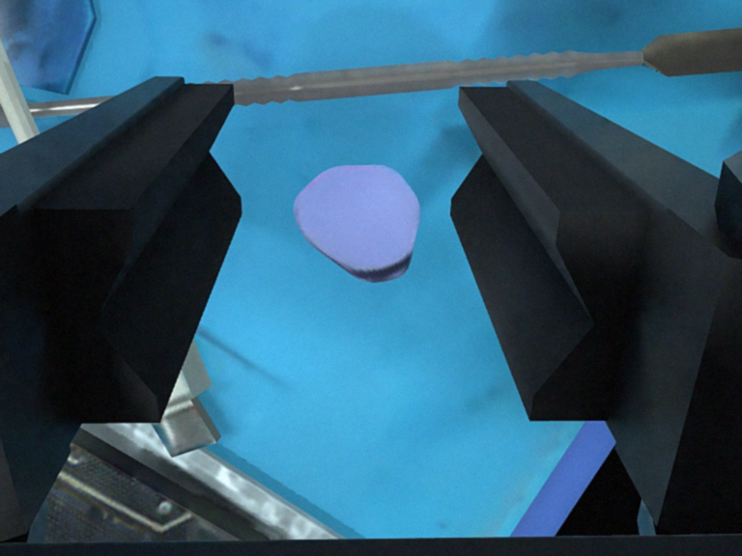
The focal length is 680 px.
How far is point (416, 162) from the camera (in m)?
0.122
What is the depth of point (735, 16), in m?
0.124
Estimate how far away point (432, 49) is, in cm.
12.2
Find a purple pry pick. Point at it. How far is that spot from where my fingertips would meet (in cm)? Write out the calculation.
Where the fingertips would meet: at (346, 152), depth ≈ 10.9 cm
Purple pry pick: at (385, 219), depth ≈ 11.9 cm
Forward = object depth − fingertip depth = 11.9 − 10.9 = 1.0 cm
Right of the fingertips ≈ 0.6 cm
Down from the fingertips ≈ 1.0 cm
Total distance = √(forward² + right² + down²) = √(1.0² + 0.6² + 1.0²) = 1.5 cm
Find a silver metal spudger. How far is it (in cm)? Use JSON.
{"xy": [706, 59], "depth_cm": 12.1}
